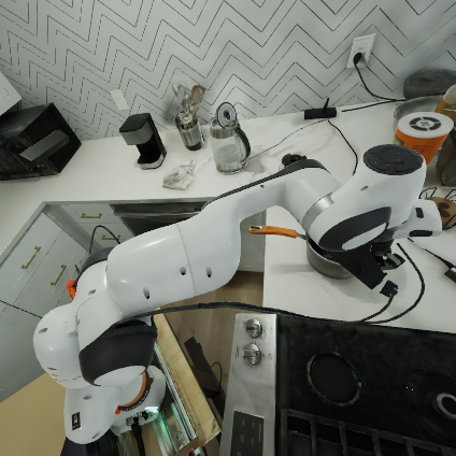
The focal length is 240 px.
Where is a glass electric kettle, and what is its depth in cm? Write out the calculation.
Location: (226, 119)
Opposite edges: (222, 103), (235, 169)
Span in the image = sqrt((235 - 222)^2 + (169 - 103)^2) = 67 px
Actual span ≈ 29.7 cm
Distance = focal length * actual span / span in the image = 240 * 29.7 / 67 = 106.4 cm
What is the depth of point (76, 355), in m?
0.380
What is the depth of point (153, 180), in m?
1.315
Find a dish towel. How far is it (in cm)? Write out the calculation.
Location: (167, 180)
Opposite edges: (163, 180), (193, 166)
Span in the image = sqrt((193 - 163)^2 + (180 - 166)^2) = 33 px
Actual span ≈ 18.3 cm
Distance = focal length * actual span / span in the image = 240 * 18.3 / 33 = 133.1 cm
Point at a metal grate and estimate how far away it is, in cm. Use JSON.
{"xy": [426, 445], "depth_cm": 48.3}
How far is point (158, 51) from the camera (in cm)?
125.1
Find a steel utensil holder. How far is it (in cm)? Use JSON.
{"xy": [194, 133], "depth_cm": 130.1}
